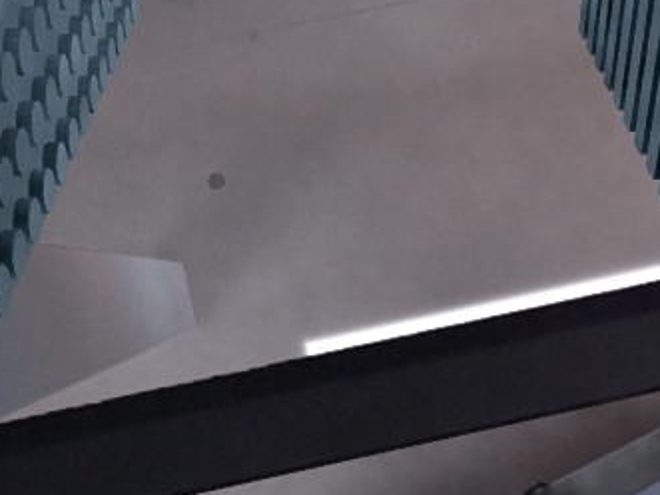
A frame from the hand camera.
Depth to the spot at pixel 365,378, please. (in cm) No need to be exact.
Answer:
17 cm
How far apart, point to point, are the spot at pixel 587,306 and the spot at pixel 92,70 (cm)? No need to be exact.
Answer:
10 cm
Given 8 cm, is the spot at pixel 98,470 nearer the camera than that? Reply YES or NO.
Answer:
NO
